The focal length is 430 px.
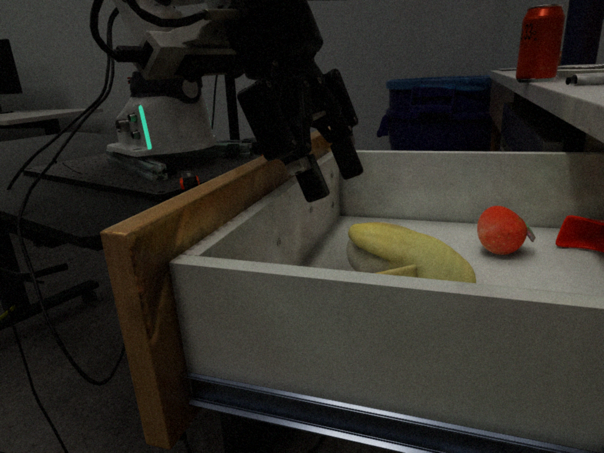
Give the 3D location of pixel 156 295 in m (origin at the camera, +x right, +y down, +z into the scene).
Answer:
(-0.086, 0.041, 0.257)

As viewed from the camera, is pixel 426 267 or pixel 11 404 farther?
pixel 11 404

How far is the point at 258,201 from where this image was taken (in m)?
0.384

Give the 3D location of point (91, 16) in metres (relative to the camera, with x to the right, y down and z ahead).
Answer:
(-0.145, -0.145, 0.299)

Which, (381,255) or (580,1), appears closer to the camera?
(381,255)

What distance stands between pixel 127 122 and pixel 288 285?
2.195ft

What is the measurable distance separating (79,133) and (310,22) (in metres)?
1.456

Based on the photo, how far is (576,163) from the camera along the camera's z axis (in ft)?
1.676

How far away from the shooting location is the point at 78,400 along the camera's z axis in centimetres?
131.8

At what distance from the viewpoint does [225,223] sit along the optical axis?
1.085 feet

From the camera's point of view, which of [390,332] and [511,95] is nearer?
[390,332]

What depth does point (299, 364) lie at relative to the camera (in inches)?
10.26

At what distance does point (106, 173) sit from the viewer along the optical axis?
0.800 meters

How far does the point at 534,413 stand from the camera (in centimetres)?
22.2

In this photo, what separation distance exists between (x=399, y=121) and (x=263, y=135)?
73.65 inches

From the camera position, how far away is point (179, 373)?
0.285m

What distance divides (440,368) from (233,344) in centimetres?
12.4
